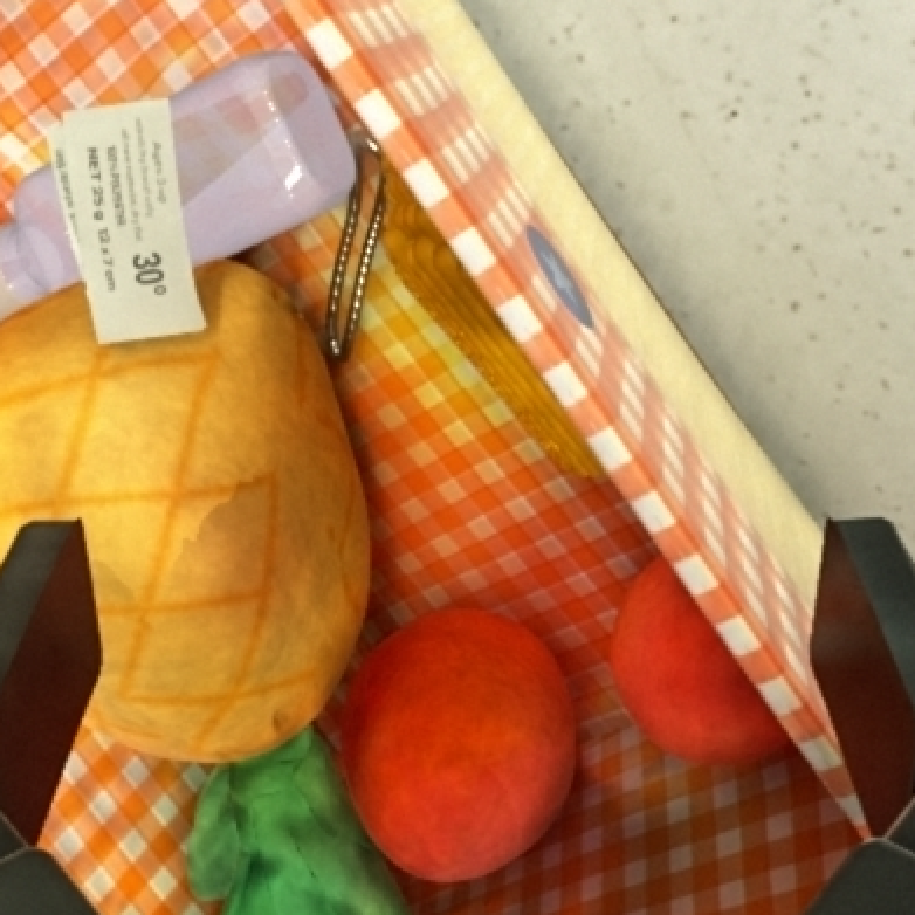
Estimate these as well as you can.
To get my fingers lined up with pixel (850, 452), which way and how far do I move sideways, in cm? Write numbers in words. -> Eight centimetres right
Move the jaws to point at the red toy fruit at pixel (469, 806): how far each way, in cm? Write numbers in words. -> Zero centimetres right, then ten centimetres down
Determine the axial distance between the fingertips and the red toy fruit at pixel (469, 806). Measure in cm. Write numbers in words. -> Six centimetres
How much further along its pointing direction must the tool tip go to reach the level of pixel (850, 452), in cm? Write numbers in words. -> Ten centimetres
